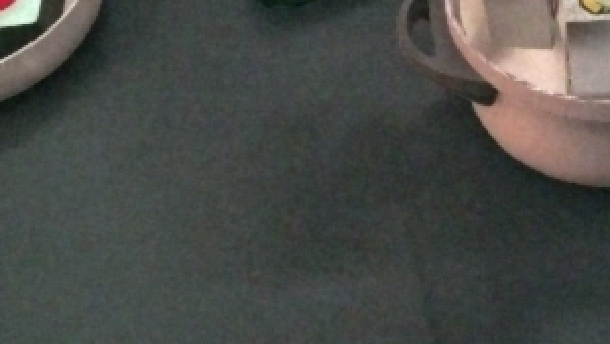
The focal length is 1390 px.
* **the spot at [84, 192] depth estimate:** 52 centimetres.
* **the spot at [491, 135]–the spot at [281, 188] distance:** 8 centimetres.
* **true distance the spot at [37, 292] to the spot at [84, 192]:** 4 centimetres.
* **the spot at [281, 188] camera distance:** 51 centimetres.
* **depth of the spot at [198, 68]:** 55 centimetres.
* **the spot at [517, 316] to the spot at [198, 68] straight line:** 17 centimetres.
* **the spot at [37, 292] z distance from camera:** 49 centimetres.
